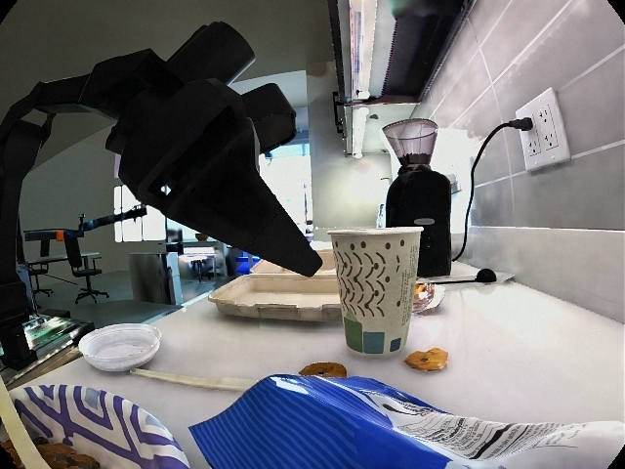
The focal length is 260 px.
Next, the distance between the black coffee scoop seen at column 482, row 277 and the white patterned paper cup seen at column 373, row 328. [centimeters] A rough figure will do.
34
Next, the distance between the cream plastic knife seen at column 219, row 384 and the small white round dish seen at column 116, row 348. [centimeters] A rough figure will do.
14
Next, the distance between the spot at pixel column 136, row 163 and the spot at pixel column 212, row 216. [centimeters] A rough figure will do.
4
